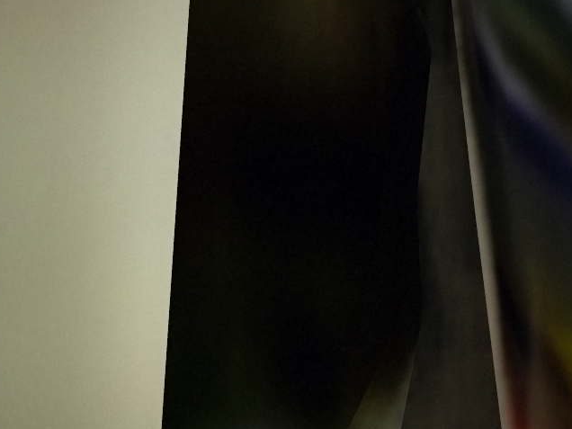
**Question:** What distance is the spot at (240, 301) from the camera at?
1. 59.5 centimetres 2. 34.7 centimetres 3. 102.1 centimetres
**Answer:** 1.

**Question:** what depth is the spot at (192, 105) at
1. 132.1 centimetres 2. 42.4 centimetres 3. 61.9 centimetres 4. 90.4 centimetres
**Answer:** 3.

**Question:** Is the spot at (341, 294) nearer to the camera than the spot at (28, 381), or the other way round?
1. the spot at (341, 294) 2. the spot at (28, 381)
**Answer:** 2.

